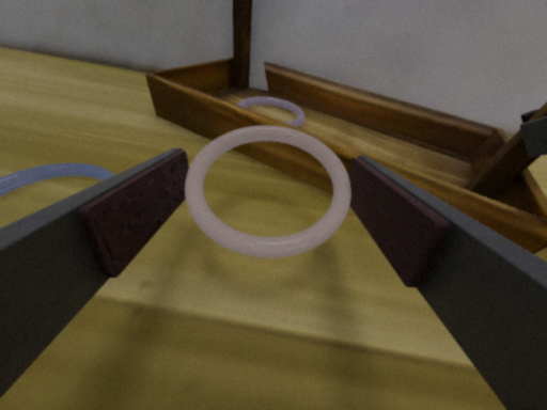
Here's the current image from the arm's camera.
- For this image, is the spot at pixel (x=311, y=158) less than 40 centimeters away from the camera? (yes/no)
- Yes
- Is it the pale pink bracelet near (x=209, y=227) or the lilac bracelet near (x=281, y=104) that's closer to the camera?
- The pale pink bracelet
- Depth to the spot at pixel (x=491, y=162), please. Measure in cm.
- 14.6 centimeters
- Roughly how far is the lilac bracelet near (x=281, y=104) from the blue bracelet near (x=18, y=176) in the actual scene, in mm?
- 220 millimeters
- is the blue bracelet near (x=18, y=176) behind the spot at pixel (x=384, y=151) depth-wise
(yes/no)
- No
